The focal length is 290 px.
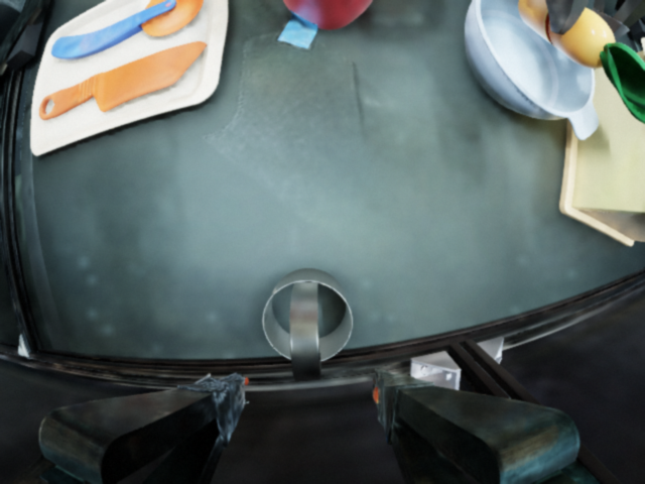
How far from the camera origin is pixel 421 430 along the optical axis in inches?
2.32

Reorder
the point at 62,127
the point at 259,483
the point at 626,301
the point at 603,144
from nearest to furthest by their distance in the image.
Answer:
the point at 259,483 < the point at 603,144 < the point at 62,127 < the point at 626,301

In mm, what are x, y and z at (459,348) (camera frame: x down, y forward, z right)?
(76, 183, 98)

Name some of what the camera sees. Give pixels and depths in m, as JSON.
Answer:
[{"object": "round ring", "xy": [304, 285], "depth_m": 0.161}, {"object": "toy pizza cutter", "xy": [153, 22], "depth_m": 0.166}, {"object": "orange toy carrot", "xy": [577, 40], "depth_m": 0.089}, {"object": "toy knife", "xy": [126, 86], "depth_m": 0.173}]

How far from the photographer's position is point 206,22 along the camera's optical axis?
17.5 centimetres

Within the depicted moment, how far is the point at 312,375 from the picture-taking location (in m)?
0.136

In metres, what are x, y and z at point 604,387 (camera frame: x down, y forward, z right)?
(0.099, 0.113, 0.191)

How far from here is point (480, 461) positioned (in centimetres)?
3.4

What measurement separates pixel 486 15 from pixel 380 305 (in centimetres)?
26.2

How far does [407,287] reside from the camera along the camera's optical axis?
20.5 centimetres

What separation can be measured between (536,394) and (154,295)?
29.0 centimetres

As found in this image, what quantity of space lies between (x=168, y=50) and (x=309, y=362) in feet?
0.787

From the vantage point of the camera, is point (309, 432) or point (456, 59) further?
point (456, 59)

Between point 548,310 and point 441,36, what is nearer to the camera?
point 441,36

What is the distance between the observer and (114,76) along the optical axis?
17.1 cm

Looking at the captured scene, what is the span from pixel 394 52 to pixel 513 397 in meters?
0.244

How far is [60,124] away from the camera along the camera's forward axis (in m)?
0.180

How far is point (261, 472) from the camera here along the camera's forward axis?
12.1 cm
